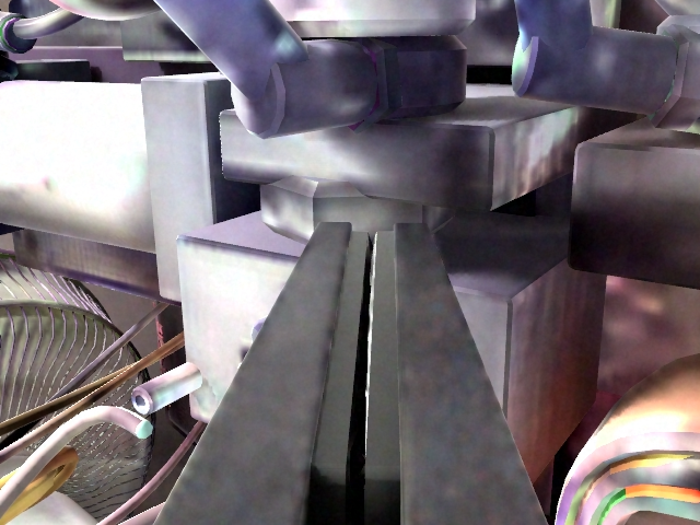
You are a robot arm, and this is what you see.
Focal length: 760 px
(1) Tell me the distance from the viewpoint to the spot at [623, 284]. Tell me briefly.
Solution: Relative to the camera, the spot at [623, 284] sits at a depth of 203mm.
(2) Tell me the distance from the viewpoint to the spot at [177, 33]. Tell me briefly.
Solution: Relative to the camera, the spot at [177, 33] sits at a depth of 225mm.
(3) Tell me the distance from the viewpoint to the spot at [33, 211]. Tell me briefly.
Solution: Relative to the camera, the spot at [33, 211] sits at a depth of 216mm.
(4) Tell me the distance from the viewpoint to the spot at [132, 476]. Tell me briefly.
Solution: Relative to the camera, the spot at [132, 476] sits at a depth of 566mm.
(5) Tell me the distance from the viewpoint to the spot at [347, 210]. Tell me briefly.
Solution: Relative to the camera, the spot at [347, 210] sits at a depth of 121mm.
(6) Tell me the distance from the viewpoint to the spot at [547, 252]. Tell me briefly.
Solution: Relative to the camera, the spot at [547, 252] sits at a depth of 136mm.
